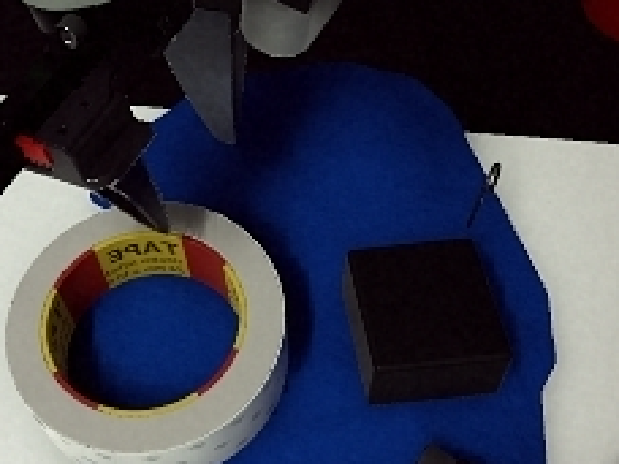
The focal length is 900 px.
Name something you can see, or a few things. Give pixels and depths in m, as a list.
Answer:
- white patterned tape roll (71,278): 0.372 m

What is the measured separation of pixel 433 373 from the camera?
13.73 inches

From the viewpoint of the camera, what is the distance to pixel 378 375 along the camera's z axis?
34.5 centimetres

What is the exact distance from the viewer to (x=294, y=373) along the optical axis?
1.246 ft

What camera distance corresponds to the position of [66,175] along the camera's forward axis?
270 mm

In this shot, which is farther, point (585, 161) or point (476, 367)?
point (585, 161)

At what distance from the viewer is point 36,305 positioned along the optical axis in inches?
14.17

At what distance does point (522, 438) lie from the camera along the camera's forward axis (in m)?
0.369

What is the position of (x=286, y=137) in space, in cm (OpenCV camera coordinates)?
(-1.2, -4.7, 44.8)

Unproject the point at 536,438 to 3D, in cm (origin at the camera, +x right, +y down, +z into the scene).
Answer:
(8.8, 8.1, 37.2)

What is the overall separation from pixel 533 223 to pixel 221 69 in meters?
0.173

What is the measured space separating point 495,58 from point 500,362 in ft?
4.117

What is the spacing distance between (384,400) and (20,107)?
0.600 ft

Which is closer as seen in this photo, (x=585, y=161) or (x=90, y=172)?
(x=90, y=172)

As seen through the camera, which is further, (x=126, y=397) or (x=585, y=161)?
(x=585, y=161)

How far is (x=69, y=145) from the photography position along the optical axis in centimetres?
25.9

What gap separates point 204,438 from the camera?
1.082 ft

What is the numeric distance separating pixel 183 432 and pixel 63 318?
84 millimetres
